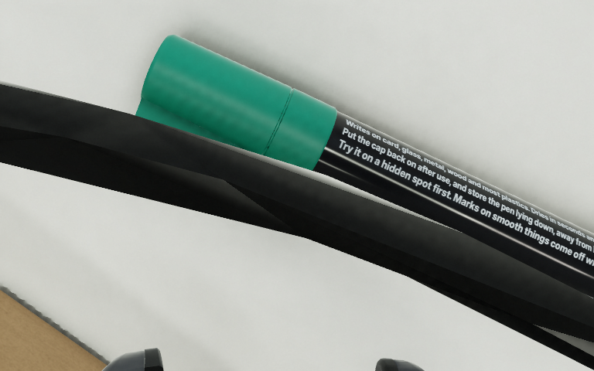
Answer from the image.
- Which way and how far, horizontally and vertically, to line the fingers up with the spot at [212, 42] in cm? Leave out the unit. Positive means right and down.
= -2.1, -4.8
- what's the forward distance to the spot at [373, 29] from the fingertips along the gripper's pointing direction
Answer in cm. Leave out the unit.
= 5.2
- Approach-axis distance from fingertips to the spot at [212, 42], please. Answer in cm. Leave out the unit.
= 5.4
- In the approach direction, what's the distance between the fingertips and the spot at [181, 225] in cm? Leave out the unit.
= 5.4
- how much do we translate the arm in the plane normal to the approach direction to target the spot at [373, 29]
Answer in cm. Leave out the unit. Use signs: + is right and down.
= +1.6, -5.1
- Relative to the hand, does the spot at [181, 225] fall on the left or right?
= left
